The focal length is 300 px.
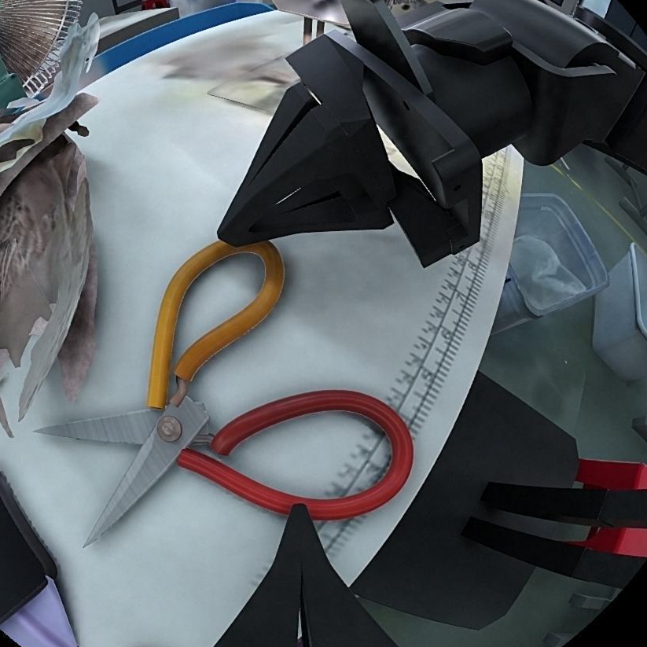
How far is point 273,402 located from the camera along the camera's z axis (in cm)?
12.1

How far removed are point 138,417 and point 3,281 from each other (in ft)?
0.427

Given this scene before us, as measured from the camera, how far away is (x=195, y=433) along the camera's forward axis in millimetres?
112

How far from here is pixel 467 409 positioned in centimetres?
66.3

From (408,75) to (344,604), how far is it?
0.470ft

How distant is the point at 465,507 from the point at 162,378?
739mm

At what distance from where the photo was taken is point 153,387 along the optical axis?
114 mm

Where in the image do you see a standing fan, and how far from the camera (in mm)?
(16,90), 199 mm

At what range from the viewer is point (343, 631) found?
4.3 cm

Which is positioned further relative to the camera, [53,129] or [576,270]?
[576,270]

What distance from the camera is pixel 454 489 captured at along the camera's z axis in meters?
0.592

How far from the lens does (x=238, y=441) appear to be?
0.112 metres

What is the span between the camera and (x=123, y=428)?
10.9 centimetres

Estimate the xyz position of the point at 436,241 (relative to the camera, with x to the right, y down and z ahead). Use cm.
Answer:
(4.4, -3.1, 10.9)

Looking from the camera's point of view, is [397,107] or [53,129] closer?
[397,107]

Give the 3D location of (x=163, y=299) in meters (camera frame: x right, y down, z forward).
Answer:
(-0.075, -0.011, 0.129)

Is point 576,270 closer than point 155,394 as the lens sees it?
No
